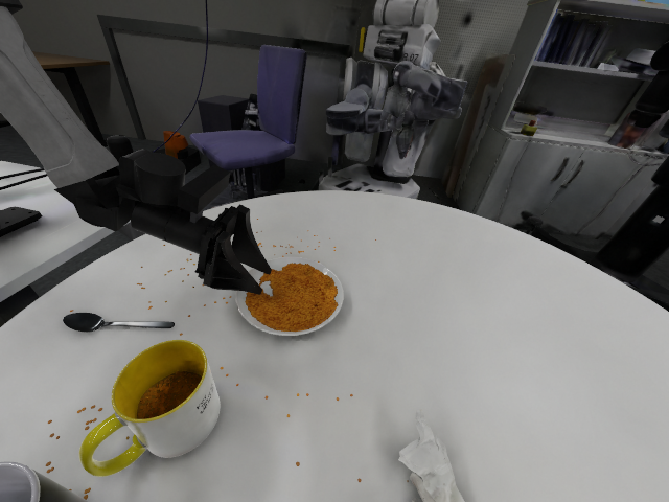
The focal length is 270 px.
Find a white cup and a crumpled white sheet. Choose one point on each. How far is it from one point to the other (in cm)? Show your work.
White cup: at (183, 408), depth ≈ 24.9 cm
Crumpled white sheet: at (422, 459), depth ≈ 28.9 cm
Offset across the image ≈ 24.7 cm
Depth offset = 28.9 - 24.9 = 4.0 cm
Total distance = √(offset across the image² + depth offset²) = √(24.7² + 4.0²) = 25.0 cm
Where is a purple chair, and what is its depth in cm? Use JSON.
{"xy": [260, 145], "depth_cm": 165.1}
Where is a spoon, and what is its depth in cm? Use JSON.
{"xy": [90, 325], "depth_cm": 40.5}
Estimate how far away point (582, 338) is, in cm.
47.8
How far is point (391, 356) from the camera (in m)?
0.415
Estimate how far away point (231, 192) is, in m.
2.179
